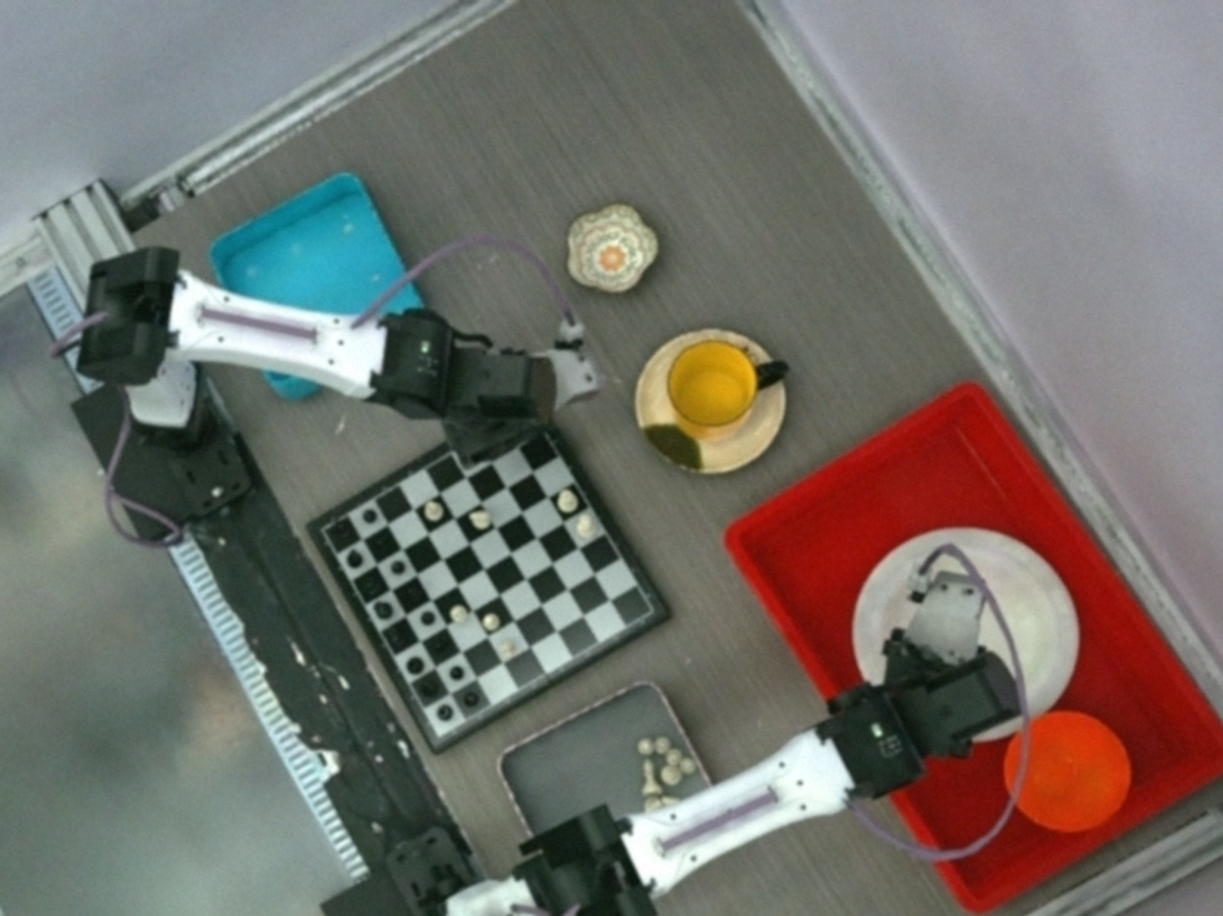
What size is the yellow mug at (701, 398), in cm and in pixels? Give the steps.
Real size ≈ 9.9 cm
Edge pixels: (678, 425), (744, 352)
Size in pixels = √((744 - 678)² + (425 - 352)²) = 98 px
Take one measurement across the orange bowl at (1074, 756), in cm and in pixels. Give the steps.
Real size ≈ 11.3 cm
Edge pixels: (1066, 831), (1085, 714)
Size in pixels = √((1085 - 1066)² + (831 - 714)²) = 119 px
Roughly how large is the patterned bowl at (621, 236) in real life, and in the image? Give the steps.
Real size ≈ 9.9 cm
Edge pixels: (574, 282), (640, 216)
Size in pixels = √((640 - 574)² + (282 - 216)²) = 93 px
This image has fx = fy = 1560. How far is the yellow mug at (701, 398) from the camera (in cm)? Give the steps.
Distance from the camera = focal length · real size / size in pixels = 1560 · 9.9 / 98 = 157.6 cm
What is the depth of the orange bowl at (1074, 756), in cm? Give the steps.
Distance from the camera = focal length · real size / size in pixels = 1560 · 11.3 / 119 = 148.1 cm
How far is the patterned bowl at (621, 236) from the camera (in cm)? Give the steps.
Distance from the camera = focal length · real size / size in pixels = 1560 · 9.9 / 93 = 166.1 cm
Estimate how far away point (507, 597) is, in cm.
162.6
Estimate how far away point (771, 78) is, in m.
1.681
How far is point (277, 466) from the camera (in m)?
1.702
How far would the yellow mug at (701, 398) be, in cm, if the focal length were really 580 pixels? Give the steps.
Distance from the camera = focal length · real size / size in pixels = 580 · 9.9 / 98 = 58.6 cm
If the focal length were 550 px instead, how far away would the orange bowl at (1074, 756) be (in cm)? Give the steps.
Distance from the camera = focal length · real size / size in pixels = 550 · 11.3 / 119 = 52.2 cm
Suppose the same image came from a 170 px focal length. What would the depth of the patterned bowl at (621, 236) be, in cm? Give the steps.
Distance from the camera = focal length · real size / size in pixels = 170 · 9.9 / 93 = 18.1 cm
